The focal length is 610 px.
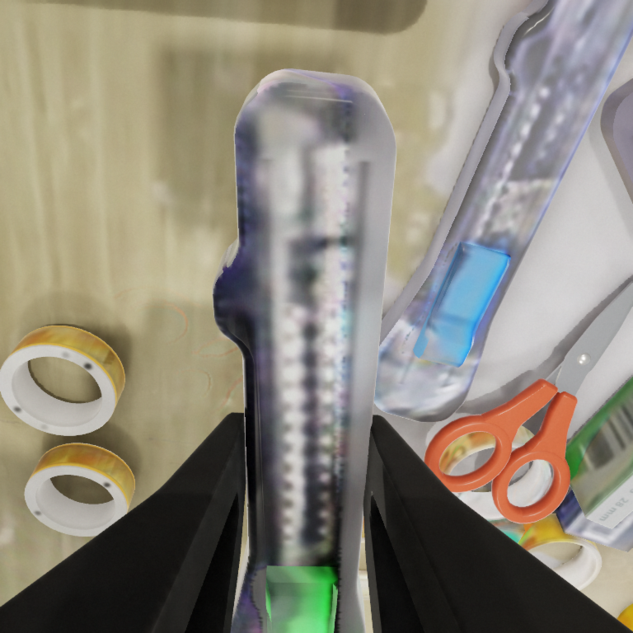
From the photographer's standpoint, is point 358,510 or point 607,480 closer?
point 358,510

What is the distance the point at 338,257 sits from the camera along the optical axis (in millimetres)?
88

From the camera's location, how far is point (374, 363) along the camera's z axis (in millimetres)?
98

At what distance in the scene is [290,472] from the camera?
0.110 meters

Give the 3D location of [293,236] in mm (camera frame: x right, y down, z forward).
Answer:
(-3, -11, 86)

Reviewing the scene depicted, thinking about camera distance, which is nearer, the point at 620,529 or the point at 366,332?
the point at 366,332

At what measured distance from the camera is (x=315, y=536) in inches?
4.66

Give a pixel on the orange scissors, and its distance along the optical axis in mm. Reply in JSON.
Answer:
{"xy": [603, 329], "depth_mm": 181}

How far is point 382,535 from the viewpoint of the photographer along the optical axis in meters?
0.102

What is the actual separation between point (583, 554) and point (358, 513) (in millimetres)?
166

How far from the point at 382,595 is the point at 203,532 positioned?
38mm

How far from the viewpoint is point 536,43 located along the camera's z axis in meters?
0.137

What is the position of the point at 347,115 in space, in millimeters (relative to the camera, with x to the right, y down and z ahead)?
(4, -26, 78)

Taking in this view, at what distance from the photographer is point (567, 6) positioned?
0.133 meters

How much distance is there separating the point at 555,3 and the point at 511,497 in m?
0.160

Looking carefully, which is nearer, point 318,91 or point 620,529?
point 318,91

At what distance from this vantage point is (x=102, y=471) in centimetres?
20.6

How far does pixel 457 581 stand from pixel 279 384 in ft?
0.152
